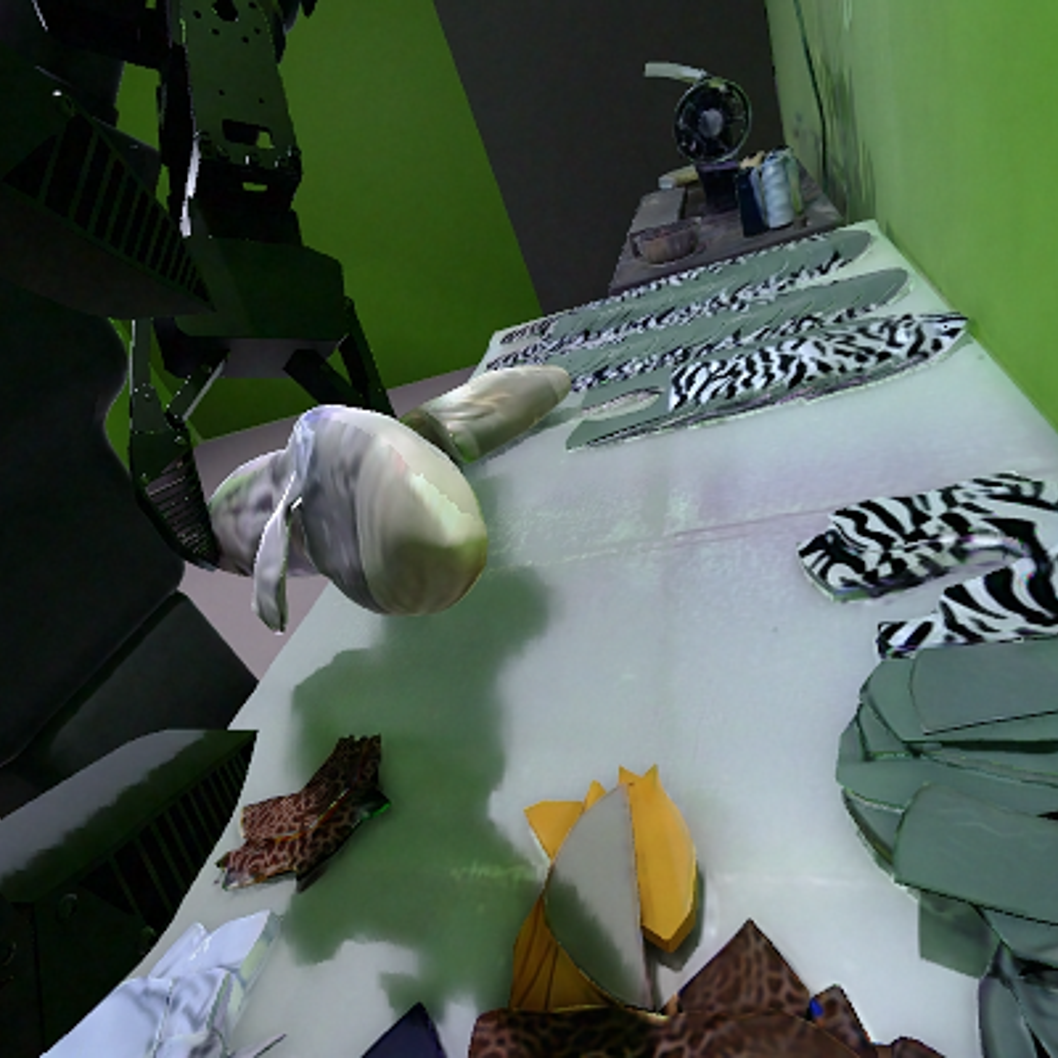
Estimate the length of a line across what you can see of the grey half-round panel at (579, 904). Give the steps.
True size: about 4.4 cm
Edge pixels: (544, 909), (639, 897)
Size in pixels = sqrt((639 - 544)^2 + (909 - 897)^2) = 96 px
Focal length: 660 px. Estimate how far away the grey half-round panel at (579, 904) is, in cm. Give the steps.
Distance = focal length * true size / size in pixels = 660 * 4.4 / 96 = 30.3 cm
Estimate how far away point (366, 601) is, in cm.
21.6
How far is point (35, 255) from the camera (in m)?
0.116
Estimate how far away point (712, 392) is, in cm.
67.7
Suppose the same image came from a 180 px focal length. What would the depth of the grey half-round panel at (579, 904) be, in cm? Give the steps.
Distance = focal length * true size / size in pixels = 180 * 4.4 / 96 = 8.3 cm
